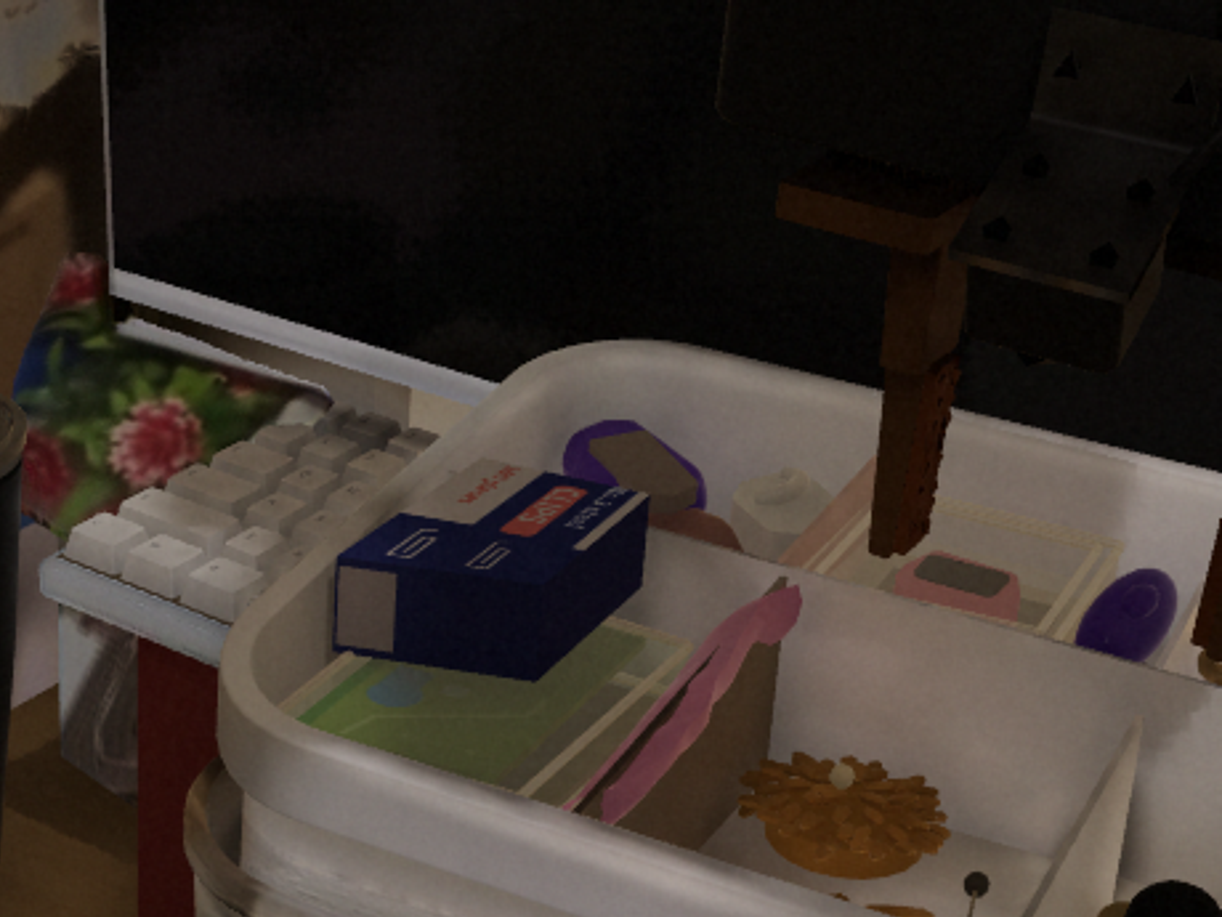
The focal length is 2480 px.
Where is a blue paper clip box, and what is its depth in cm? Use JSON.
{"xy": [479, 578], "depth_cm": 48.4}
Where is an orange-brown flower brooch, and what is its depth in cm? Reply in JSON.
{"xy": [859, 822], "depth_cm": 50.1}
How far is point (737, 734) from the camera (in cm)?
50.8
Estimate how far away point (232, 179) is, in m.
0.799
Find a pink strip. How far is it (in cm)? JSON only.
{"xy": [660, 753], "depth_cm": 45.4}
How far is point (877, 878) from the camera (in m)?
0.497
